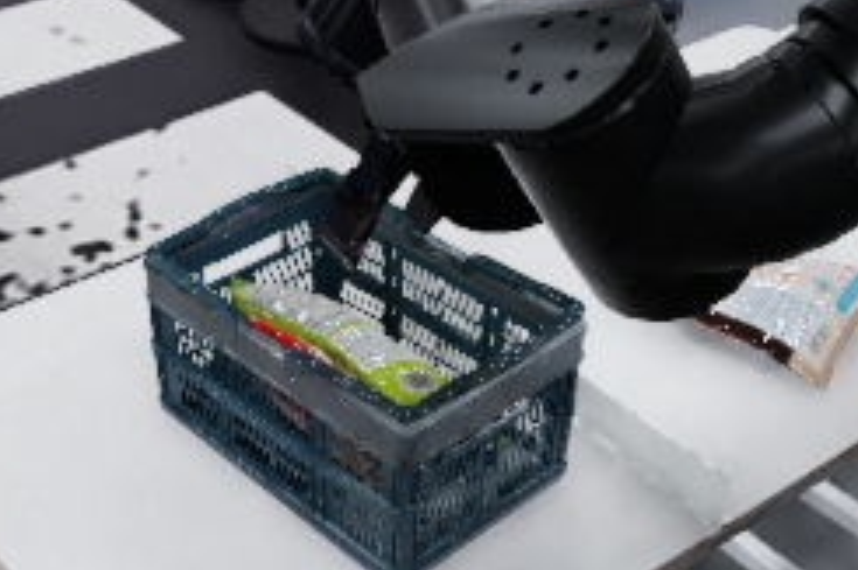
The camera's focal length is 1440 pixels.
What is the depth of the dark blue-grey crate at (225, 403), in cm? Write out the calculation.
True span ≈ 35.3 cm
Edge pixels: (201, 220), (542, 491)
Span in the image = √((542 − 201)² + (491 − 220)²) = 436 px
Depth = focal length × true span / span in the image = 1440 × 35.3 / 436 = 116.6 cm
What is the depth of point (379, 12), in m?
0.733
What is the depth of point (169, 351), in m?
1.184
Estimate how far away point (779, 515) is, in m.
2.237
